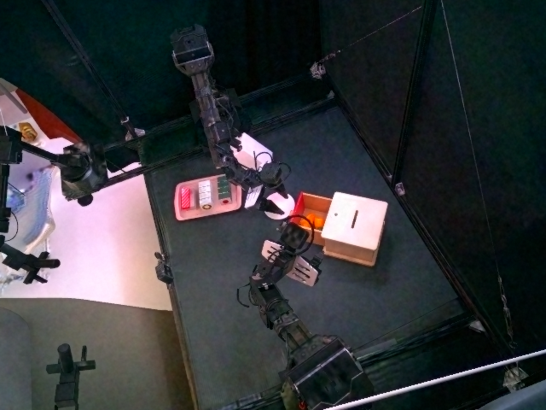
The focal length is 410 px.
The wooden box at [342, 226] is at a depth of 112.3 cm.
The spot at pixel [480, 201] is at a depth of 86.4 cm.
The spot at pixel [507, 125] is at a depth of 69.9 cm.
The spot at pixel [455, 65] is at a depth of 77.4 cm.
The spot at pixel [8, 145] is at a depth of 108.5 cm.
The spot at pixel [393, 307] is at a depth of 110.1 cm.
